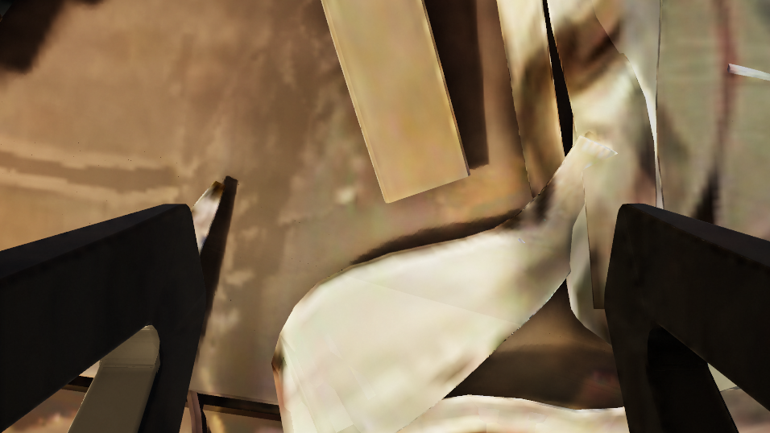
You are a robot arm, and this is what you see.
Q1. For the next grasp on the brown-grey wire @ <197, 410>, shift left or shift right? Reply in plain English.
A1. The brown-grey wire @ <197, 410>? left.

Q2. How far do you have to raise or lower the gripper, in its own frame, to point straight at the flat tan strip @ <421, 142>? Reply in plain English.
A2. The up/down offset of the flat tan strip @ <421, 142> from the tool axis, in the gripper's own frame, is 0.7 inches down.

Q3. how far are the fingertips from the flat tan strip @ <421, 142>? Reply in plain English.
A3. The flat tan strip @ <421, 142> is 2.7 inches away.

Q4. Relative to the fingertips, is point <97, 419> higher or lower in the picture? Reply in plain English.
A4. In the picture, point <97, 419> appears lower than the fingertips.

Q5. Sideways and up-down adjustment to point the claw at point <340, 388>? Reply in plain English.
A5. Move 0.5 inches left and 2.3 inches down to align with point <340, 388>.

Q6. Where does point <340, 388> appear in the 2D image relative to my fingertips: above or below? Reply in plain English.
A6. In the 2D image, point <340, 388> is below the fingertips.

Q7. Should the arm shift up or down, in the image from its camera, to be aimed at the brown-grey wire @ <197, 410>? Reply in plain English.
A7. Down, in its own frame.

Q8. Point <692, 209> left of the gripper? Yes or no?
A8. no

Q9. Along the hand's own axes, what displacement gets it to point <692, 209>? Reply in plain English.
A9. The fingertips will meet point <692, 209> after a gripper-frame move of 2.1 inches right, 0.8 inches down and 1.8 inches forward.

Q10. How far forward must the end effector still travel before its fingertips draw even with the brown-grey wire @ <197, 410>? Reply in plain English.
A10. 1.9 inches more.

